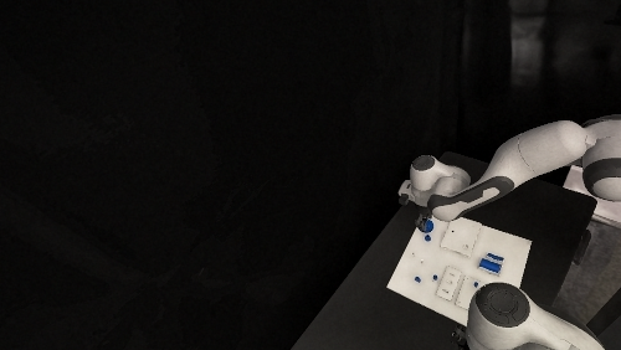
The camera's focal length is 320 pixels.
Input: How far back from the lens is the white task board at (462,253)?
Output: 45.0 inches
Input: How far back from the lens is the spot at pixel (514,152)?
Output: 29.6 inches
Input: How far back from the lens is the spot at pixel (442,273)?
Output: 44.5 inches
